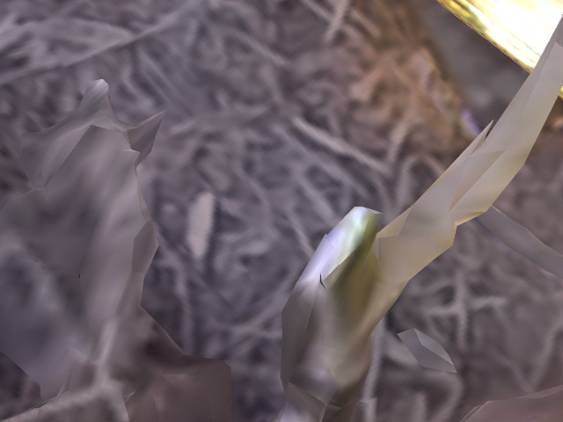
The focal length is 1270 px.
### Please report the distance between the lens and the stalk stub at <348, 275>. [centimeters]
32.3

### Estimate depth: the spot at pixel <369, 331>. [centimeters]
34.9

### Is distance camera to the spot at pixel <94, 403> smaller than 80 centimeters? Reply YES or NO.
YES

### How far is the stalk stub at <348, 275> from the spot at pixel <350, 405> (centimeters)?
8.6

### How much farther into the scene does the spot at pixel <534, 10> lie than the spot at pixel <350, 405> (centimeters)?
8.9

### Which is nearer to us in this shot, the spot at pixel <344, 274> or the spot at pixel <42, 303>?
spot at pixel <344, 274>

### Say how far the spot at pixel <369, 331> is from the spot at pixel <42, 303>. [centimeters]
12.5

### How much distance separates the camera from the spot at pixel <35, 193> (centimeters)?
45.9

